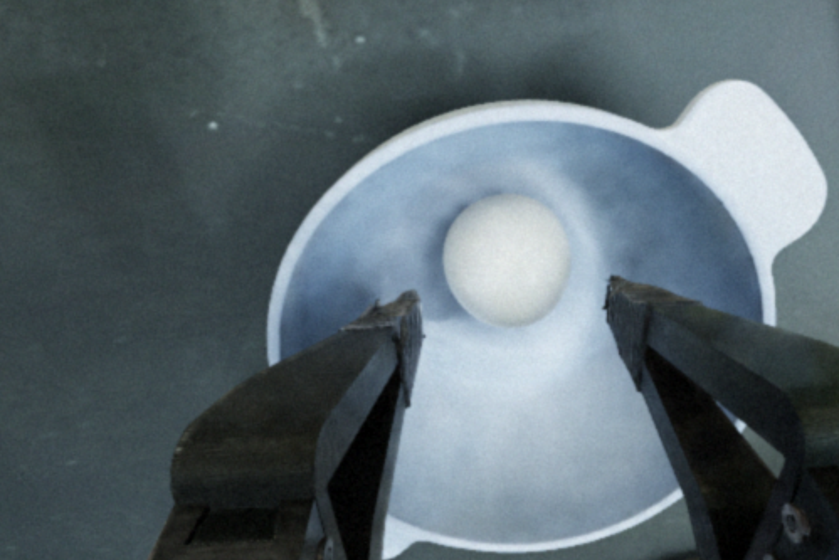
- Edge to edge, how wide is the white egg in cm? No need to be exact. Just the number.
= 4
